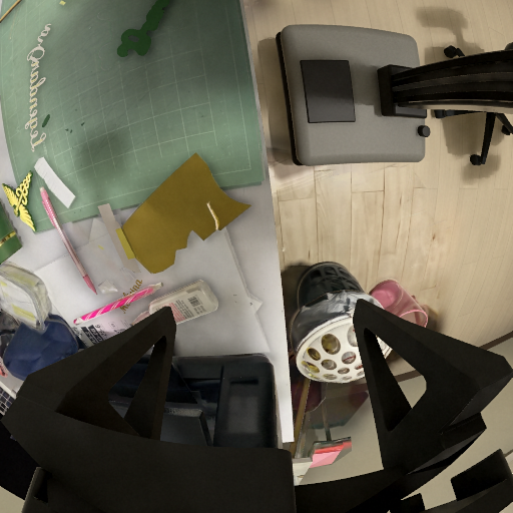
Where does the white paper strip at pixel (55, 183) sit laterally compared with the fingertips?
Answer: Around 22.2 cm left.
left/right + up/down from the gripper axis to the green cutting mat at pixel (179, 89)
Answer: The in-plane displacement from the gripper axis to the green cutting mat at pixel (179, 89) amounts to 6.8 cm left and 12.2 cm up.
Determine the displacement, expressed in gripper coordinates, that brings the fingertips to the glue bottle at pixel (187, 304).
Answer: Move the gripper 7.7 cm left, 8.8 cm down and 11.4 cm forward.
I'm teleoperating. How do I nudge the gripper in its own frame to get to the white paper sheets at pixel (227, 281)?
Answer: The fingertips will meet the white paper sheets at pixel (227, 281) after a gripper-frame move of 3.4 cm left, 6.9 cm down and 13.2 cm forward.
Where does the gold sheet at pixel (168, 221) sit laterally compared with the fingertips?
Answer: Around 8.8 cm left.
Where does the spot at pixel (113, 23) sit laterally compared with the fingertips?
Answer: Around 13.5 cm left.
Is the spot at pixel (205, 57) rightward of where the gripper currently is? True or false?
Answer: false
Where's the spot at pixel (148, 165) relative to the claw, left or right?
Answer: Left, judging by the image.
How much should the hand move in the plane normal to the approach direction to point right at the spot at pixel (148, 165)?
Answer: The in-plane displacement from the gripper axis to the spot at pixel (148, 165) amounts to 10.2 cm left and 5.6 cm up.
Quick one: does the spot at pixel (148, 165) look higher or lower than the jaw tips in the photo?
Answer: The spot at pixel (148, 165) is higher in the photo.
